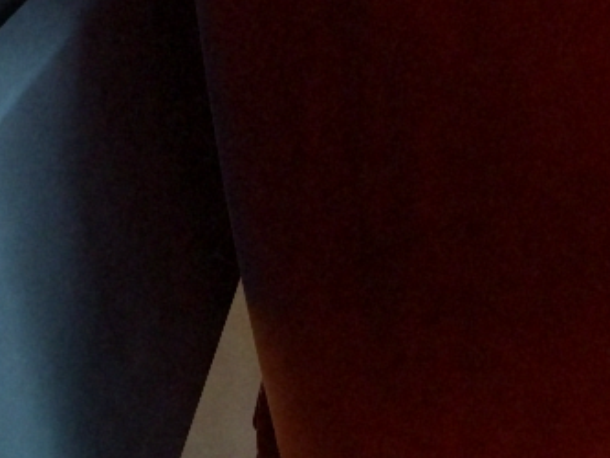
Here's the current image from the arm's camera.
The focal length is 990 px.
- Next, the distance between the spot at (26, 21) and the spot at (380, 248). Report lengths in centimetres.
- 2.0 cm
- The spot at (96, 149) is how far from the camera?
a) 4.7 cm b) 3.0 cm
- a
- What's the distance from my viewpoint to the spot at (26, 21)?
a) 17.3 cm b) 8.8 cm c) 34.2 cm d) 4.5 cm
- d
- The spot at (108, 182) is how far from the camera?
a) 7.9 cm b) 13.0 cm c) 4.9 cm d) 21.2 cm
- c
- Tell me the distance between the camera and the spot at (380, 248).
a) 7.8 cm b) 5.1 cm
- b
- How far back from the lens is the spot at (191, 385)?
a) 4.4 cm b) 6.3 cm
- b
